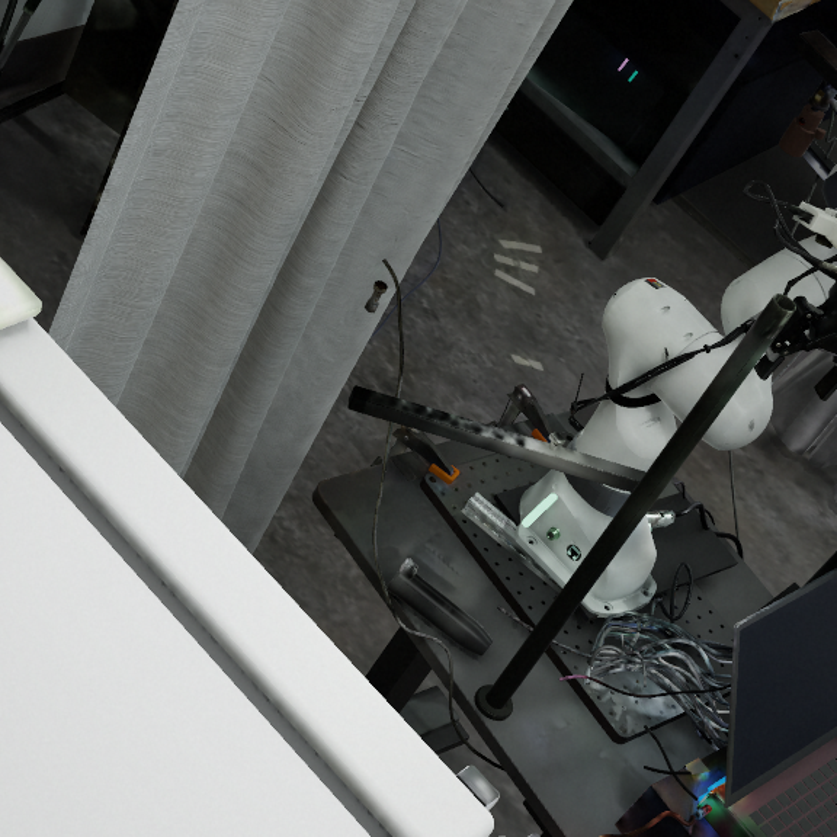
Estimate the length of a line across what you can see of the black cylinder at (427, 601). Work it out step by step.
True span ≈ 15.2 cm
Opposite edges: (397, 572), (483, 655)
Span in pixels = √((483 − 397)² + (655 − 572)²) = 120 px
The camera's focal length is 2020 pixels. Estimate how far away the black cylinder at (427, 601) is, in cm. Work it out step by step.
Distance = focal length × true span ÷ span in pixels = 2020 × 15.2 ÷ 120 = 255.9 cm
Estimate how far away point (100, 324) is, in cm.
236.7
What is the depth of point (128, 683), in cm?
120.4
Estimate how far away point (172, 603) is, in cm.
126.6
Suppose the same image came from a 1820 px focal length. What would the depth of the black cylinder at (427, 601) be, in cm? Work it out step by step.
Distance = focal length × true span ÷ span in pixels = 1820 × 15.2 ÷ 120 = 230.5 cm
